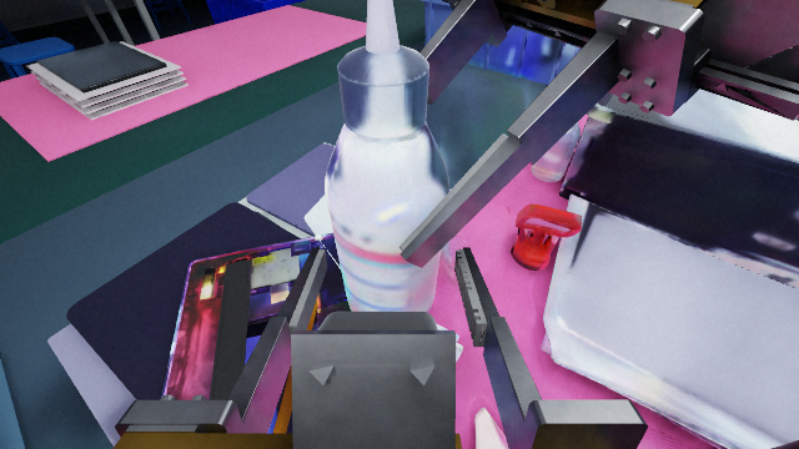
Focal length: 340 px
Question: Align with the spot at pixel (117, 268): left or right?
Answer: Left.

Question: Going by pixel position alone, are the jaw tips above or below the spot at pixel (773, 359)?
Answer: Above.

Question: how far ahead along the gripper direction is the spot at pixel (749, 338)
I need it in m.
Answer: 0.080 m.

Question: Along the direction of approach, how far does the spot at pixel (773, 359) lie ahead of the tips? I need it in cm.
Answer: 6.2 cm.

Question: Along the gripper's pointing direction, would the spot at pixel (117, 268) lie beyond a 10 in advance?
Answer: No.

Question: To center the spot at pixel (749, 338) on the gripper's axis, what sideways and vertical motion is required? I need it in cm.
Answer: Right 32.5 cm / down 13.9 cm.

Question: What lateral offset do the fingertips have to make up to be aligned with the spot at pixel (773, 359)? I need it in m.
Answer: Right 0.332 m.

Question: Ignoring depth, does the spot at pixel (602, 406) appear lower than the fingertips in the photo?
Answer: Yes.

